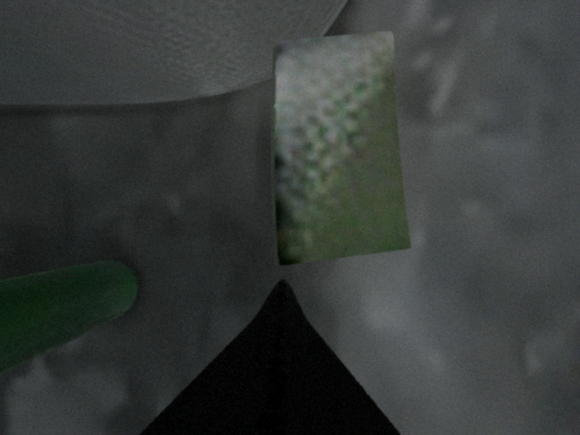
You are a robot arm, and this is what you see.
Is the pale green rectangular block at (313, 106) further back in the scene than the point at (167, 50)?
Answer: no
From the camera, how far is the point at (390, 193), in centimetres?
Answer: approx. 9 centimetres
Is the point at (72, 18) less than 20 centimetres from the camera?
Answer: yes
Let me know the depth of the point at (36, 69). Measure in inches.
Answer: approx. 6 inches
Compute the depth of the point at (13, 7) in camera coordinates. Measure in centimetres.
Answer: approx. 9 centimetres
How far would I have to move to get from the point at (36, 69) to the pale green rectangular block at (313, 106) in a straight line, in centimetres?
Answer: approx. 22 centimetres
